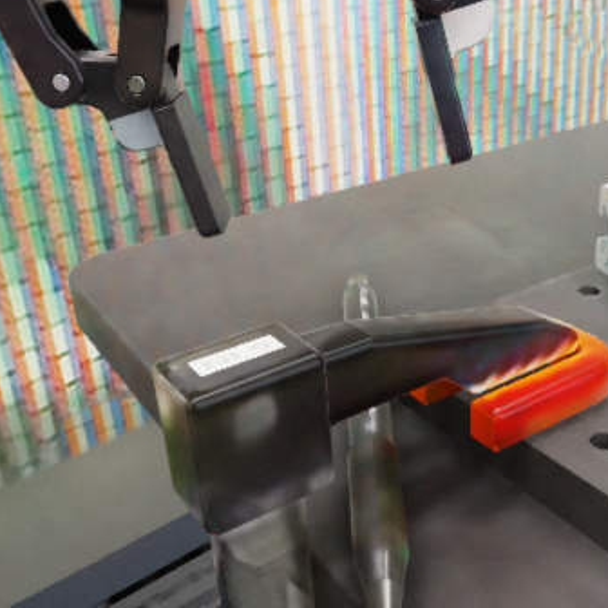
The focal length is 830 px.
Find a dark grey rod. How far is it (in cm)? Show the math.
Location: (377, 500)
Edge pixels: (351, 508), (403, 503)
Apparent size = √((403 - 351)² + (508 - 503)²) = 52 px
Physical size ≈ 1.0 cm
Distance from the camera = focal length · physical size / apparent size = 830 · 1.0 / 52 = 16.0 cm
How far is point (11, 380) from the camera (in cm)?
106.8
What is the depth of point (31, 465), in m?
1.120
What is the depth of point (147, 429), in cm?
122.4
